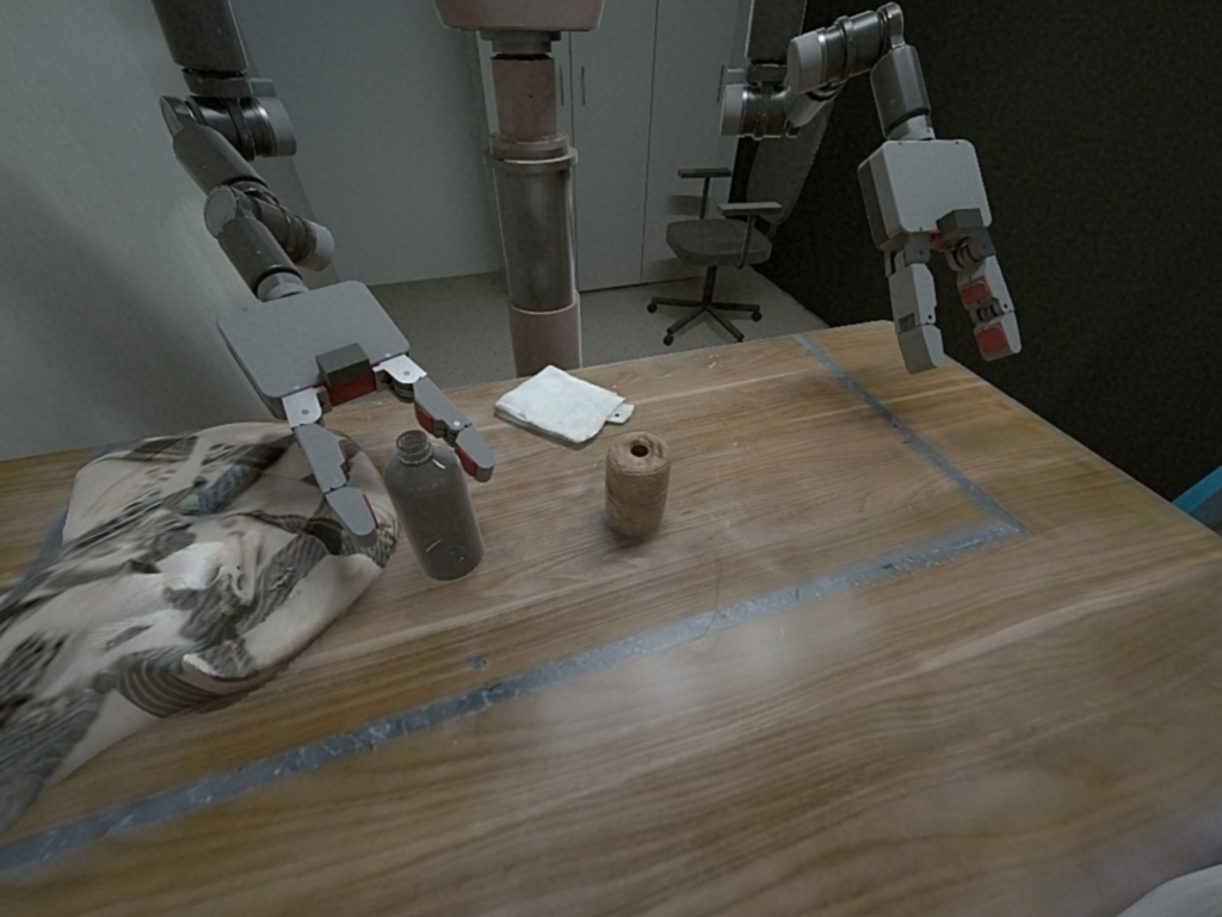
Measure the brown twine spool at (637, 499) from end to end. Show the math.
Actual size ≈ 11.9 cm
Opposite edges: (636, 537), (639, 432)
Size in pixels = √((639 − 636)² + (537 − 432)²) = 105 px
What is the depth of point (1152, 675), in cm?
44.0
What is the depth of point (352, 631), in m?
0.458
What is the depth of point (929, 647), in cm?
45.5
